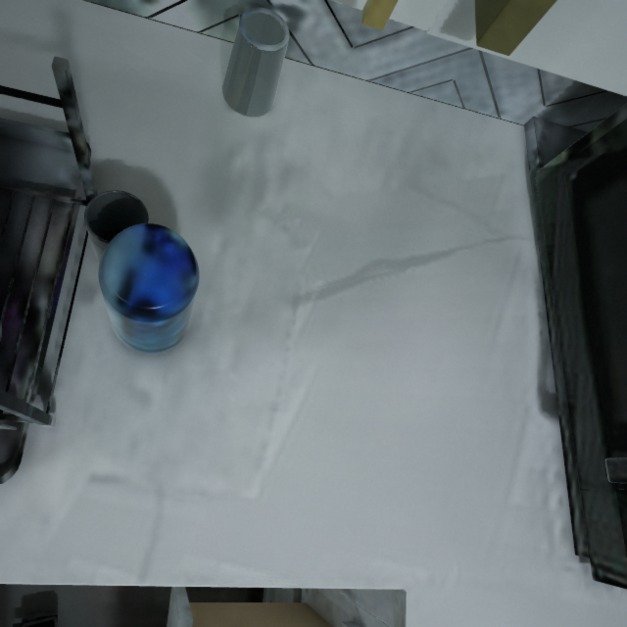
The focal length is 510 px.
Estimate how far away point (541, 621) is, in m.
0.571
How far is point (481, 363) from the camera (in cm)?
64.2
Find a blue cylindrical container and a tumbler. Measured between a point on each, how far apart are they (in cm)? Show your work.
Blue cylindrical container: pixel (157, 311), depth ≈ 41.8 cm
Tumbler: pixel (254, 58), depth ≈ 56.0 cm
Difference in the image plane ≈ 28.5 cm
Depth difference = 56.0 - 41.8 = 14.2 cm
Total distance = √(difference in the image plane² + depth difference²) = √(28.5² + 14.2²) = 31.8 cm
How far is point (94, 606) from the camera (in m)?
1.213
